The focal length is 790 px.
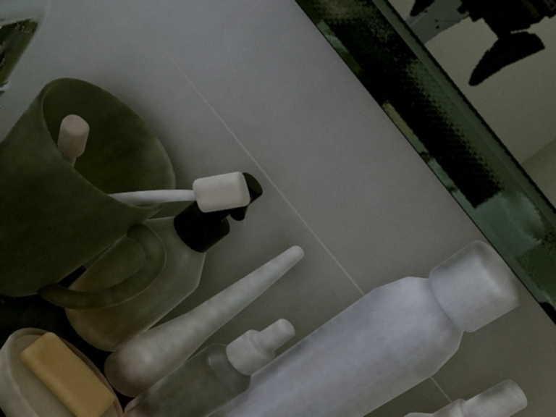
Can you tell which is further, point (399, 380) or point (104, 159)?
point (104, 159)

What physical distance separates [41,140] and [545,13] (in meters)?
0.261

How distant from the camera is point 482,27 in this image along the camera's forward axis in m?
0.410

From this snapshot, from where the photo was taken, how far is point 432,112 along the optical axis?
42.1 centimetres

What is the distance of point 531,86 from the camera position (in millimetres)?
410

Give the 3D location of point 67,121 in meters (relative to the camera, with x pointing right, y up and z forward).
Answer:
(-0.101, 0.042, 0.378)

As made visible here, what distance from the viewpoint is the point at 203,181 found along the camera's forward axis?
40.9cm

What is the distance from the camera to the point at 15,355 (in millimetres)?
411

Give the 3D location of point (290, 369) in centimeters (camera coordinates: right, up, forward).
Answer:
(0.7, -8.8, 42.8)

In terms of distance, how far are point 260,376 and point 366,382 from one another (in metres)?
0.069

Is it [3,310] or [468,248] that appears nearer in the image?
[468,248]

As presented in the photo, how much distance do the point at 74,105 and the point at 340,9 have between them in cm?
16.0

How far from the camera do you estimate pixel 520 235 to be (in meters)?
0.423

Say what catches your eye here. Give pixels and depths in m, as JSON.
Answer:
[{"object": "soap bar", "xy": [60, 364], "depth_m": 0.420}, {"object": "long whitish tapered rod", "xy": [122, 365], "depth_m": 0.466}]

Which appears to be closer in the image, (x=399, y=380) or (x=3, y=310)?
(x=399, y=380)

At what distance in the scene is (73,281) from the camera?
0.504 meters

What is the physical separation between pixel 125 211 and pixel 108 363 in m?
0.116

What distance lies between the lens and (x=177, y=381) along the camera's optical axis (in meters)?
0.444
